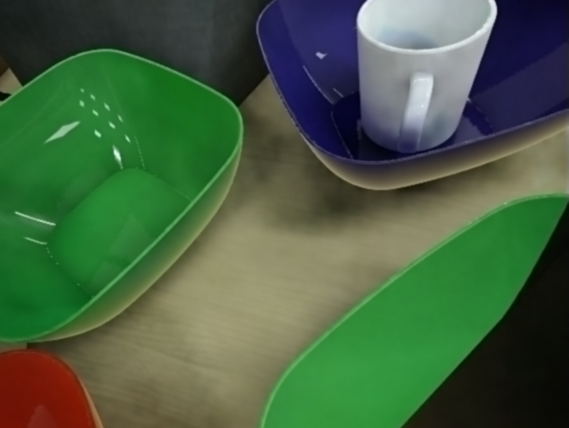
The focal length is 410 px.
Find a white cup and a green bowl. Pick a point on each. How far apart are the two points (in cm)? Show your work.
White cup: pixel (412, 82), depth ≈ 23.9 cm
Green bowl: pixel (129, 181), depth ≈ 35.3 cm
Gap in the image plane ≈ 20.2 cm
Depth gap = 35.3 - 23.9 = 11.4 cm
Total distance = √(gap in the image plane² + depth gap²) = √(20.2² + 11.4²) = 23.2 cm
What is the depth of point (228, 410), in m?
0.24
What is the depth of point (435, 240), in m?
0.27
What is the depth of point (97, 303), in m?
0.20
